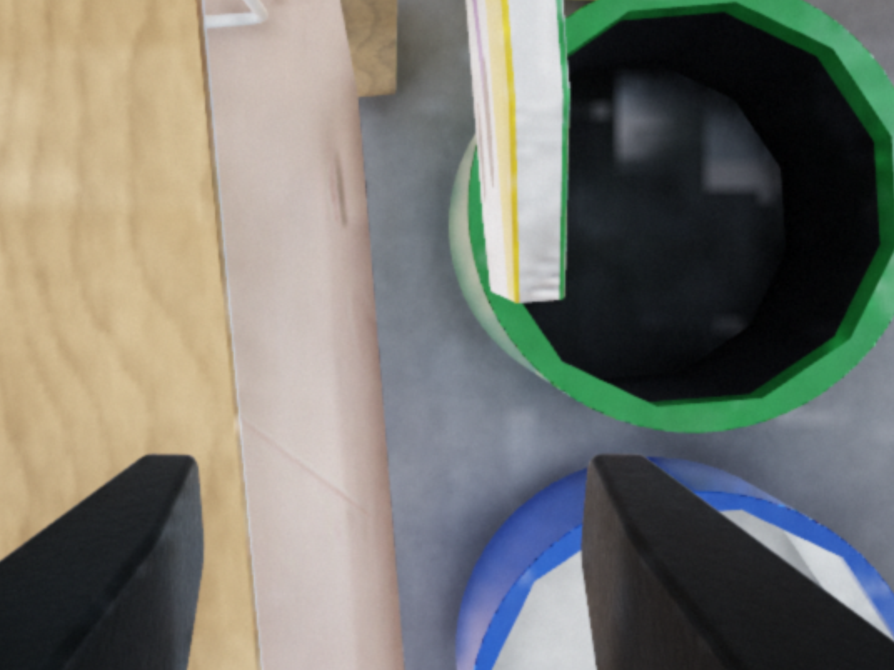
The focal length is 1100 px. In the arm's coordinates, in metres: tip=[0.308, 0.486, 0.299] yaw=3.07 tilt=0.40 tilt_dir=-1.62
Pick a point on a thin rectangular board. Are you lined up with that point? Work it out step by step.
Thin rectangular board: at (509, 15)
Spot straight below the gripper: (391, 352)
Offset right in the picture ≈ 0.009 m
Offset up in the picture ≈ 0.041 m
Picture right, in the arm's axes = (cos(yaw), sin(yaw)) = (cos(3.07), sin(3.07)) = (-0.997, 0.072)
Picture up, in the arm's axes = (-sin(yaw), cos(yaw)) = (-0.072, -0.997)
Move = offset right * picture right + offset up * picture up = 0.009 * (-0.997, 0.072) + 0.041 * (-0.072, -0.997) = (-0.012, -0.040) m
New position = tip + move = (0.308, 0.486) + (-0.012, -0.040) = (0.296, 0.446) m
Length of the move = sqrt((-0.012)^2 + (-0.040)^2) = 0.042 m
Lined up (within 0.02 m)? 0.042 >= 0.02, so no
